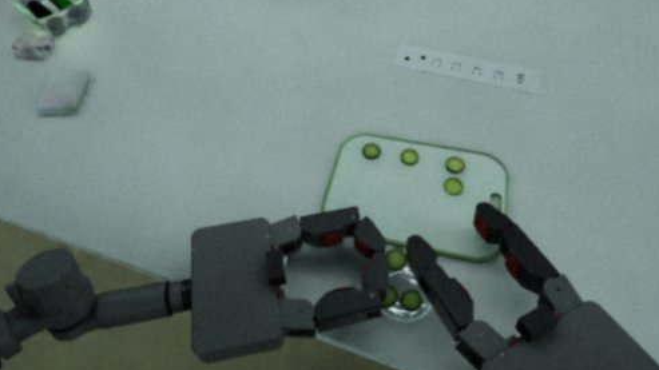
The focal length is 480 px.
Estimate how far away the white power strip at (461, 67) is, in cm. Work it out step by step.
Physical size ≈ 29.1 cm
Endpoints: (395, 54), (538, 82)
Size in pixels = √((538 − 395)² + (82 − 54)²) = 146 px
Distance = focal length × physical size / size in pixels = 480 × 29.1 / 146 = 95.7 cm
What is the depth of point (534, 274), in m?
0.627
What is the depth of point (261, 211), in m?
0.807
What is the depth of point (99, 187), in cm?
85.8
